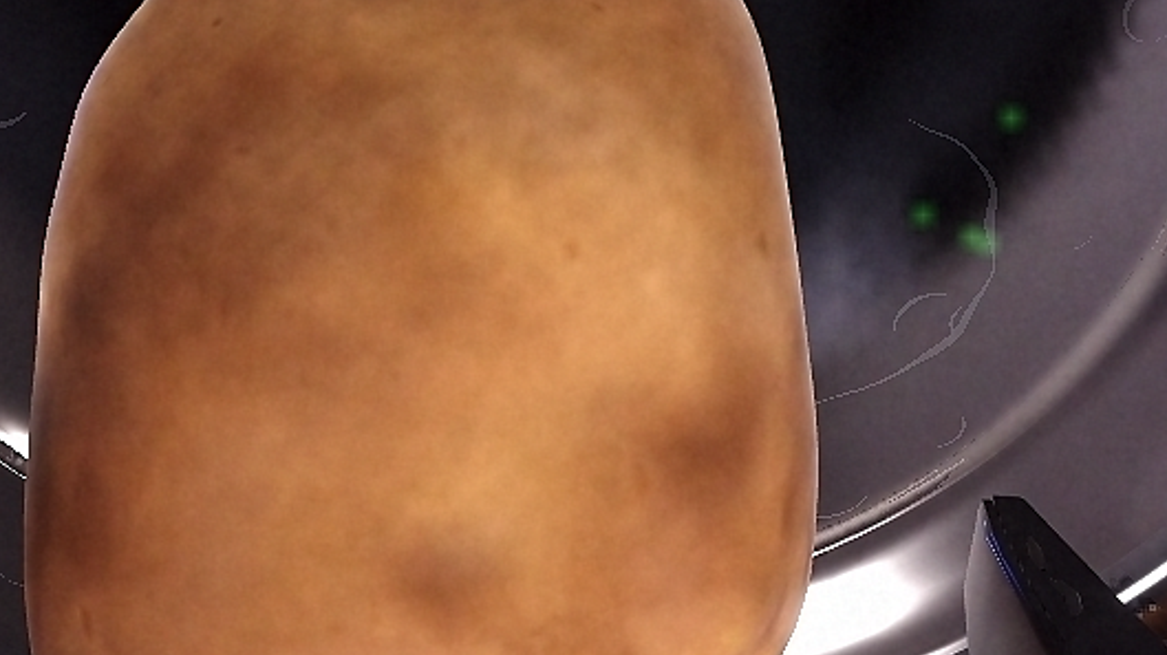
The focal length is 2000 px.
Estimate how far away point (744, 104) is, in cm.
13.0
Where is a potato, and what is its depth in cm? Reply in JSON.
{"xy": [420, 263], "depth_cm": 12.1}
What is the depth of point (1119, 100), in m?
0.173
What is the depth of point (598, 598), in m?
0.131
